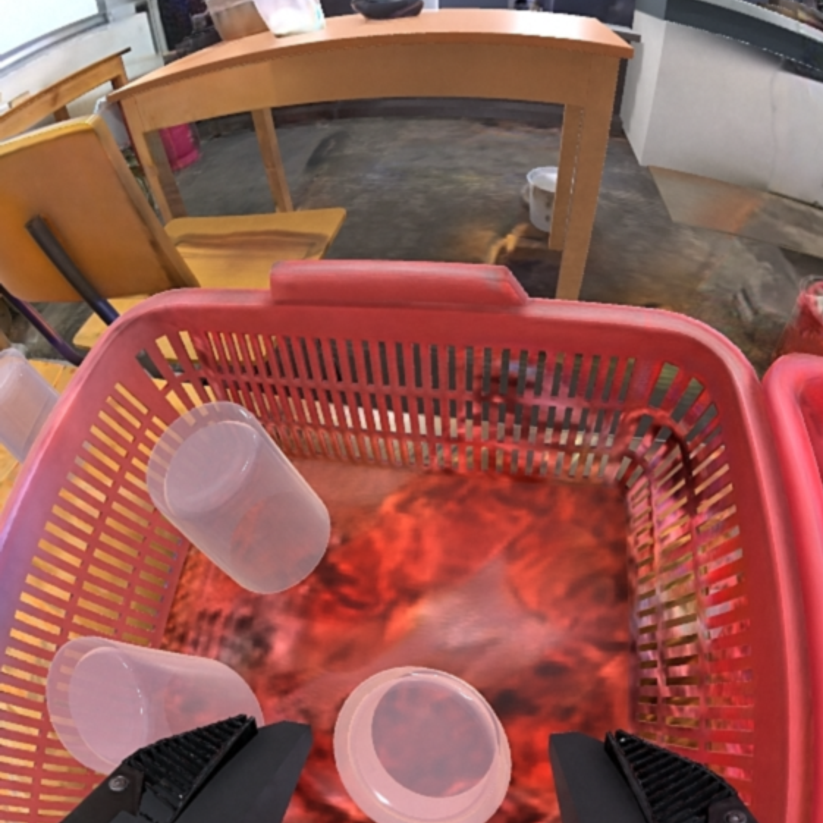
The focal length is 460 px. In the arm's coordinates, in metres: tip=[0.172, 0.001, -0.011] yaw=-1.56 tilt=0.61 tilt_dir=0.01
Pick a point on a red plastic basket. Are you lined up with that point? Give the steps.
Red plastic basket: at (520, 637)
Spot straight below the gripper: (441, 712)
Offset right in the picture ≈ 0.037 m
Offset up in the picture ≈ 0.037 m
Picture right, in the arm's axes = (cos(yaw), sin(yaw)) = (cos(-1.56), sin(-1.56)) = (0.011, -1.000)
Picture up, in the arm's axes = (-sin(yaw), cos(yaw)) = (1.000, 0.011)
Move = offset right × picture right + offset up × picture up = 0.037 × (0.011, -1.000) + 0.037 × (1.000, 0.011) = (0.037, -0.037) m
New position = tip + move = (0.172, 0.001) + (0.037, -0.037) = (0.209, -0.036) m
Distance to move = √(0.037² + (-0.037)²) = 0.052 m
Lined up (within 0.02 m)? 0.052 ≥ 0.02, so no
